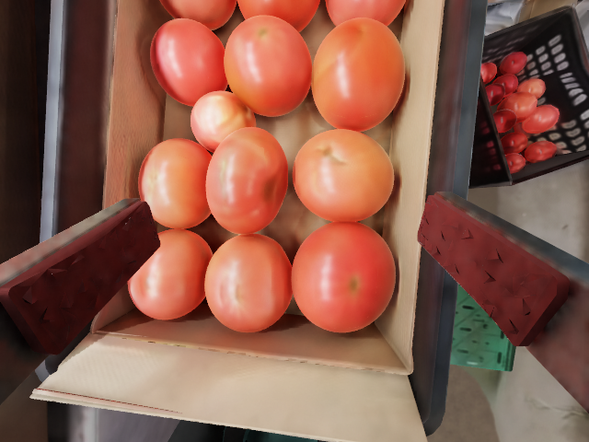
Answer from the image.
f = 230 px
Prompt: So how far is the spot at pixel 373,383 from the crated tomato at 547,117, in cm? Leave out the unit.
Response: 108.7

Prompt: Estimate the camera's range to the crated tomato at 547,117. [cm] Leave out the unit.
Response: 77.4

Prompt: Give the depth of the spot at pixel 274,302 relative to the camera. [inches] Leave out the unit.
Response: 8.8

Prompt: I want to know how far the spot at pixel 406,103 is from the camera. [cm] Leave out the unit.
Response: 24.2

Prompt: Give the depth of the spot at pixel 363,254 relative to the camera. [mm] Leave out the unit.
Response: 203

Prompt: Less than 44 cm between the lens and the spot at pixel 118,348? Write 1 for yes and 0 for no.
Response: 1

